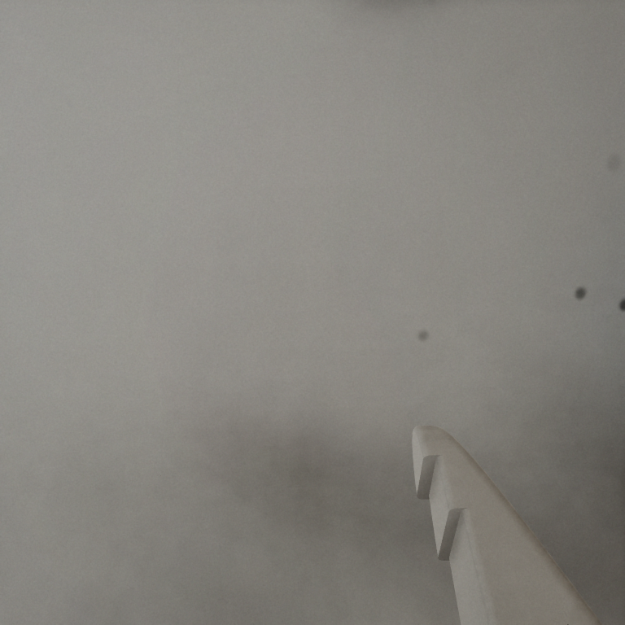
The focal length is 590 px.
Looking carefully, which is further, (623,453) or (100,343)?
(623,453)

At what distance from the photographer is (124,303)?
16.7 cm

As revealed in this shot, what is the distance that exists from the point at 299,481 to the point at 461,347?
6.8cm

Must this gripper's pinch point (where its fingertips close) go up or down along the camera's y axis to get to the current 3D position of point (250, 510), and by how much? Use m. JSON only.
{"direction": "down", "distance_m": 0.043}

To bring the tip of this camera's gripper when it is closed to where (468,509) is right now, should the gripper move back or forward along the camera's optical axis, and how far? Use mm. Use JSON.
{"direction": "back", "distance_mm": 20}

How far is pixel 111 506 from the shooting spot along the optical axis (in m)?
0.179

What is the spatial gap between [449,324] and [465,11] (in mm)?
92

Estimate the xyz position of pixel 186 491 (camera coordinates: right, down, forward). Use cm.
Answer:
(-3.9, 5.6, 18.3)

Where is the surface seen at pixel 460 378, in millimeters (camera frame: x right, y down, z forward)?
(49, 22, 194)

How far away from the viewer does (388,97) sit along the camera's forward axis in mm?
170

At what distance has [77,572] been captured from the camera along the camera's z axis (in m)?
0.181

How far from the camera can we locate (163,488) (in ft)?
0.594

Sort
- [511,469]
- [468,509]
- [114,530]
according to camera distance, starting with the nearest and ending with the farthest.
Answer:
[468,509], [114,530], [511,469]

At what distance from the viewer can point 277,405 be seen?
0.600 feet

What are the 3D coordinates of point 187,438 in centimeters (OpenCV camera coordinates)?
(-3.8, 3.8, 17.9)

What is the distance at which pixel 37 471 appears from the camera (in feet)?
0.563

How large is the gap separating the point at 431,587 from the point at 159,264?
147 mm

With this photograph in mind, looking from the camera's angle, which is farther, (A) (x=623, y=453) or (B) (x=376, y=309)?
(A) (x=623, y=453)

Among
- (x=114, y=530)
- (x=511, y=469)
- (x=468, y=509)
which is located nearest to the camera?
(x=468, y=509)

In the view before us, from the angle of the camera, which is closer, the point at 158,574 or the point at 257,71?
the point at 257,71

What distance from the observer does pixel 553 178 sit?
186 mm

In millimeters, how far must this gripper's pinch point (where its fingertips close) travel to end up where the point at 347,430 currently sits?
91

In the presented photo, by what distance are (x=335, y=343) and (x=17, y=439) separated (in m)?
0.096

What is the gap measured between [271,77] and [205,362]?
8.3cm

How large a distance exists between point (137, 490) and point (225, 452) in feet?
0.093

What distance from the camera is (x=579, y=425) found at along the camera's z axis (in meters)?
0.208

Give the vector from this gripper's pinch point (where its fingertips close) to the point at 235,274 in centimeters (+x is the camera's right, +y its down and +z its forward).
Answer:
(-2.3, -3.1, 7.0)
